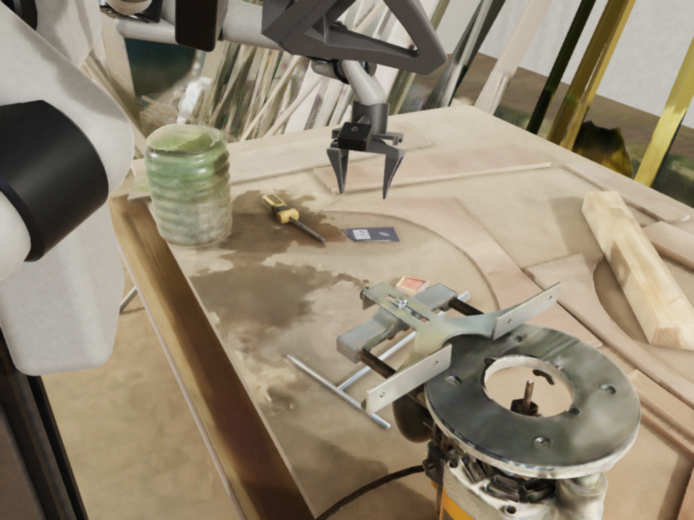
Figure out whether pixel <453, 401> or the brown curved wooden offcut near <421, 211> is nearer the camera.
Pixel <453, 401>.
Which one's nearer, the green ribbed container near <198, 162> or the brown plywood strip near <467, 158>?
The green ribbed container.
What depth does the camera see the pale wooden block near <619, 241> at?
1.10 meters.
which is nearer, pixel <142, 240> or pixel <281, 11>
Pixel <281, 11>.
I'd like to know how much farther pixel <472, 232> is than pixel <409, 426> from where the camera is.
0.61 meters.
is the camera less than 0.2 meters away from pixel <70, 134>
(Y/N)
N.
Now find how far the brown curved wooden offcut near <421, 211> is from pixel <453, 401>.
0.84 meters.
